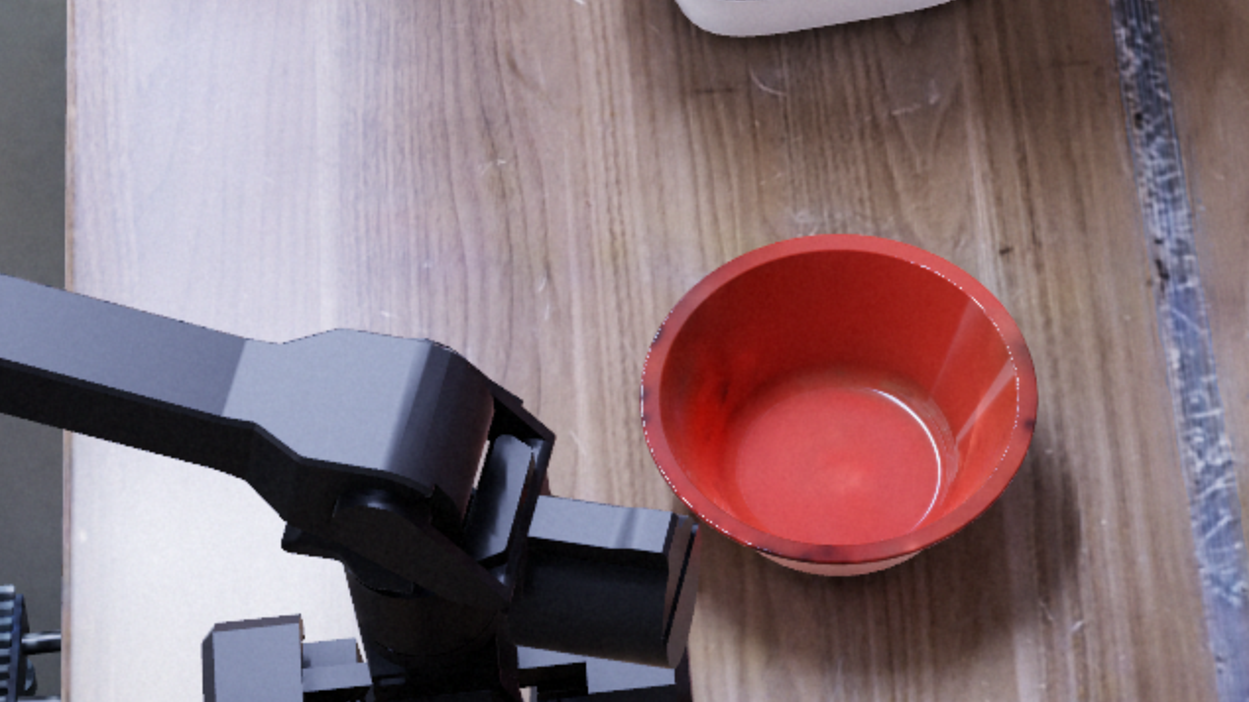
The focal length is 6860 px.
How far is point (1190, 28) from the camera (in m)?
3.02
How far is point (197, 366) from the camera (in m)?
2.49
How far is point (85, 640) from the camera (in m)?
2.82
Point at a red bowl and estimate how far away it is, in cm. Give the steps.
Location: (801, 402)
Edge pixels: (670, 487), (1006, 311)
Span in pixels = √((1006 - 670)² + (487 - 311)²) = 379 px
True span ≈ 16.2 cm
Depth = focal length · true span / span in pixels = 6860 · 16.2 / 379 = 293.2 cm
